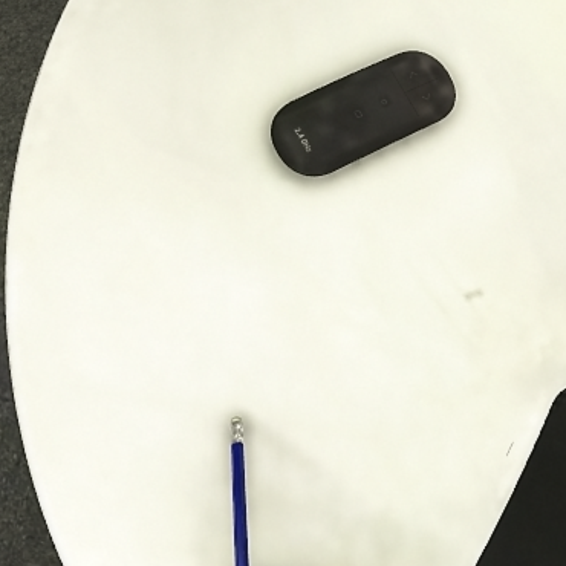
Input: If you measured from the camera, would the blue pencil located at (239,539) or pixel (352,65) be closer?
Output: blue pencil located at (239,539)
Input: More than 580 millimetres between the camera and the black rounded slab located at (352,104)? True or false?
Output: false
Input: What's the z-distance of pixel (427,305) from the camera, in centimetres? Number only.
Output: 34.8
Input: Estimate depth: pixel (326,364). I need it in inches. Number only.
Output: 13.4
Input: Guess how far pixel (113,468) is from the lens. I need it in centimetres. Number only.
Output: 32.8
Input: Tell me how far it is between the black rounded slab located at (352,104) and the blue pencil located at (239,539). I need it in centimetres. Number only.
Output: 25.5
